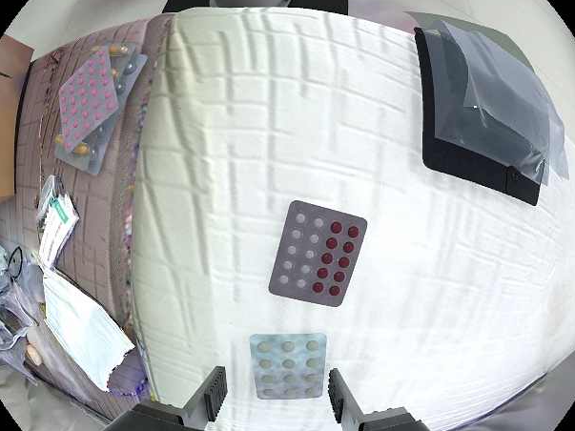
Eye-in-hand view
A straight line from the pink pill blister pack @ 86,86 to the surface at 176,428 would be 9 in long.
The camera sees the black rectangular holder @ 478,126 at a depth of 4 in.
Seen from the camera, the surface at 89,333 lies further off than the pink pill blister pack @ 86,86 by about 1 in.
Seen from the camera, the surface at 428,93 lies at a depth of 5 in.
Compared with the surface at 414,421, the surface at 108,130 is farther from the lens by 3 in.
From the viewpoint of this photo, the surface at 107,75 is 4 in away.
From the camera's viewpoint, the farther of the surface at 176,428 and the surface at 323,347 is the surface at 323,347.
